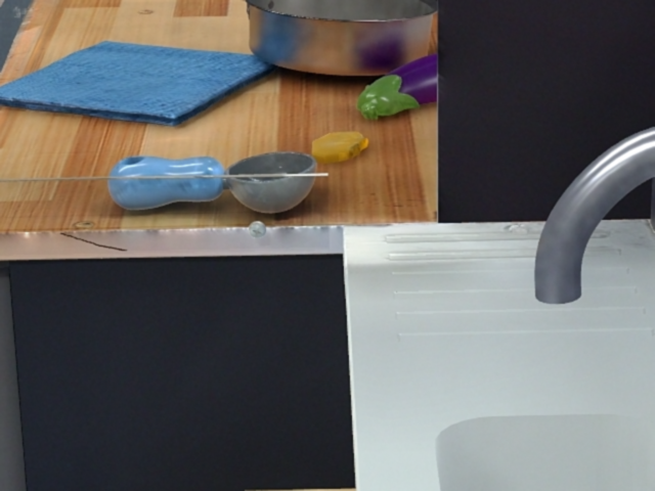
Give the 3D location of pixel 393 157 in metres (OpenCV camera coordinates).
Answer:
(0.029, -0.038, 0.871)

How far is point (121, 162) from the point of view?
0.810 meters

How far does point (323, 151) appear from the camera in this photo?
0.864 m

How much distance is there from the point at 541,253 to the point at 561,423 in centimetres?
12.9

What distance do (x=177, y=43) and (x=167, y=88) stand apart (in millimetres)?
103

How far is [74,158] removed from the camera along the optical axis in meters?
0.877

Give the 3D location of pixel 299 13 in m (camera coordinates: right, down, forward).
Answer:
(-0.015, -0.120, 1.041)

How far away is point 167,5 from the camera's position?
112.7 centimetres

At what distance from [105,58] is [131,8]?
12.5cm

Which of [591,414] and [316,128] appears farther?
[316,128]

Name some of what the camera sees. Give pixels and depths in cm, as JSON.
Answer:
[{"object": "purple toy eggplant", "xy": [413, 81], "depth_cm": 93.6}, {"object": "blue cloth", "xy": [205, 82], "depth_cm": 96.1}]

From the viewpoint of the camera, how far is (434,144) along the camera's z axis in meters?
0.885

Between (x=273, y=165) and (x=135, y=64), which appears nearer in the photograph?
(x=273, y=165)

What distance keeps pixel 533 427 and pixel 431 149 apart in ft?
0.876

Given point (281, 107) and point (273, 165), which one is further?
point (281, 107)

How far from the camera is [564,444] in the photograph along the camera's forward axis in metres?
0.634

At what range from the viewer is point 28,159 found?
87.7 centimetres

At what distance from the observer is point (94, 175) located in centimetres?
85.5
